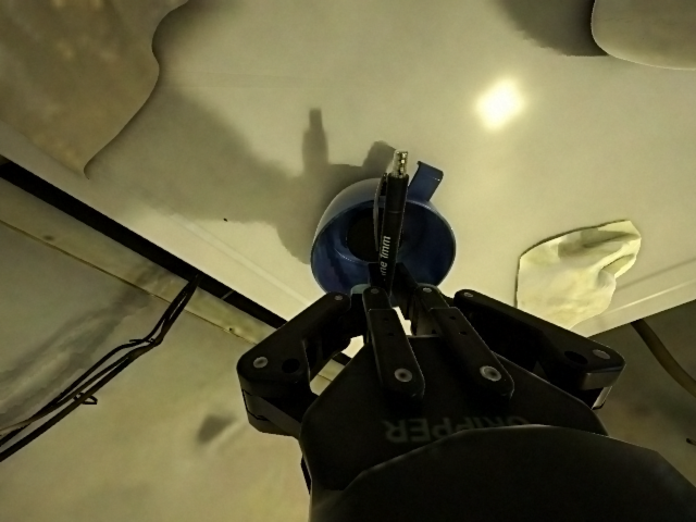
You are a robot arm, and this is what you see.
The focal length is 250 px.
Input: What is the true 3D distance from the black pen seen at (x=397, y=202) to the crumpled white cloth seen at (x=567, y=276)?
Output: About 20.5 cm
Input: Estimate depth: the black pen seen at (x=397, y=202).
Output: About 12.7 cm
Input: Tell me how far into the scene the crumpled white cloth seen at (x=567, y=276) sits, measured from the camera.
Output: About 22.6 cm
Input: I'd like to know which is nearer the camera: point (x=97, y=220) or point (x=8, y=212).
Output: Point (x=8, y=212)
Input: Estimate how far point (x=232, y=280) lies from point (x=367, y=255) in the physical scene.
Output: About 14.5 cm
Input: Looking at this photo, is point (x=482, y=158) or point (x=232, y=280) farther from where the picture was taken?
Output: Point (x=232, y=280)
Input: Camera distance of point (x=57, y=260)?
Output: About 25.9 cm
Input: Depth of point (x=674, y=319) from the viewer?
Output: About 48.0 cm
